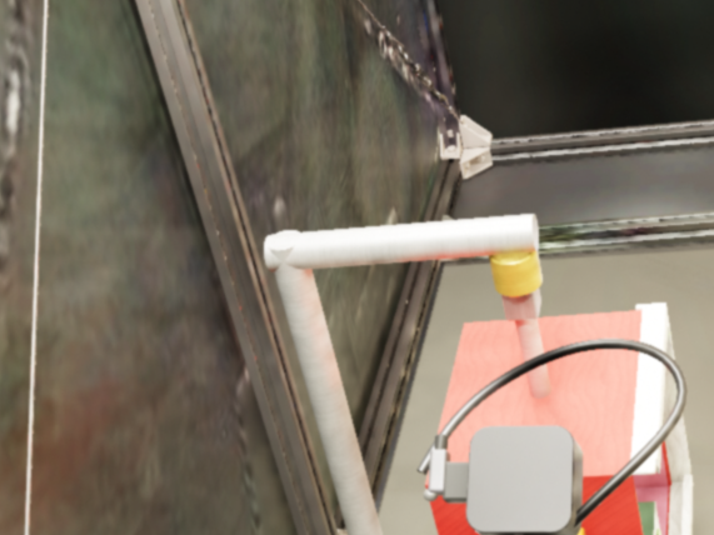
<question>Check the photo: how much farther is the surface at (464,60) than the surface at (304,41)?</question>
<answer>38.3 centimeters.</answer>
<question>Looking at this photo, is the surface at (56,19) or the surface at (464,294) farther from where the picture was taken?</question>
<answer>The surface at (464,294).</answer>
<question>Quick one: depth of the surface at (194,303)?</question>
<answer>88.4 centimeters.</answer>
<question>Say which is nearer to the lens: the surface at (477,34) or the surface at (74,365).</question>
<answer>The surface at (74,365).</answer>
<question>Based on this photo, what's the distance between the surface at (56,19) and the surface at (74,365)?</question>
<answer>16.3 centimeters.</answer>
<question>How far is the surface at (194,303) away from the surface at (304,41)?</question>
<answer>29.9 centimeters.</answer>
